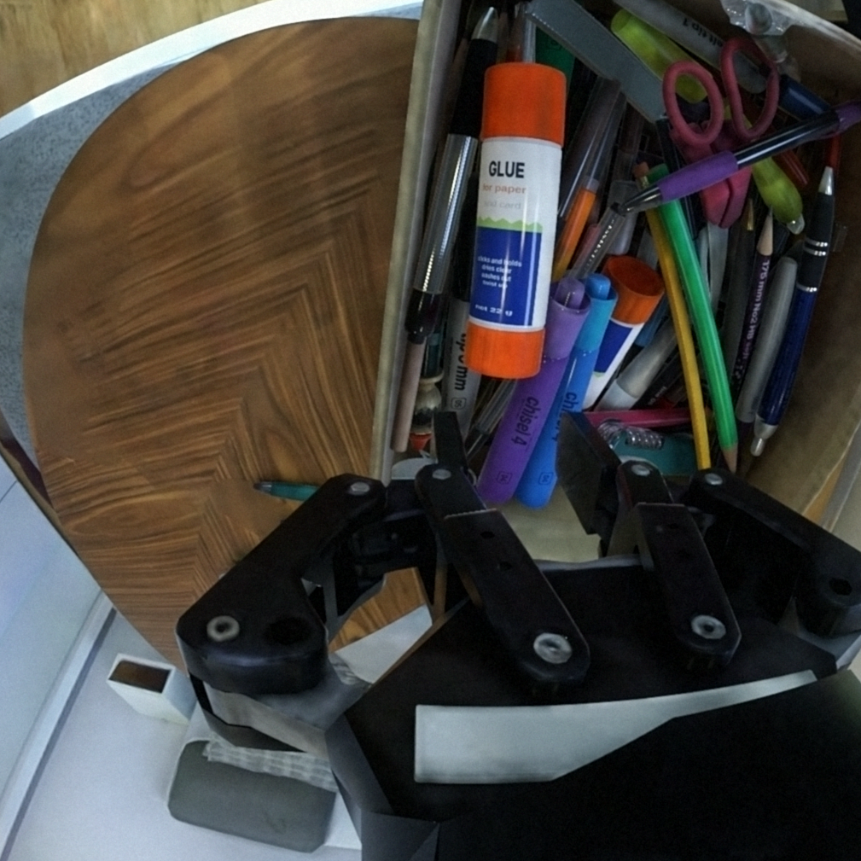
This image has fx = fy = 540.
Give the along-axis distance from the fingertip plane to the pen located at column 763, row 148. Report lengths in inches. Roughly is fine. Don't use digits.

one inch

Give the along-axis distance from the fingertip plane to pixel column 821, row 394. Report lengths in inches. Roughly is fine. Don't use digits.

one inch

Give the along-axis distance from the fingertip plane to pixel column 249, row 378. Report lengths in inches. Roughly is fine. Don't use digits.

six inches

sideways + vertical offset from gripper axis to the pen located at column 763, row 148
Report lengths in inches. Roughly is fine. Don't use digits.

right four inches / up four inches

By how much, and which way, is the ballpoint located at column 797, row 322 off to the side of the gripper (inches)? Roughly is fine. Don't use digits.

right five inches

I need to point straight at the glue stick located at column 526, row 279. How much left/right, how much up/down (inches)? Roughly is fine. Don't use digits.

right zero inches / up two inches

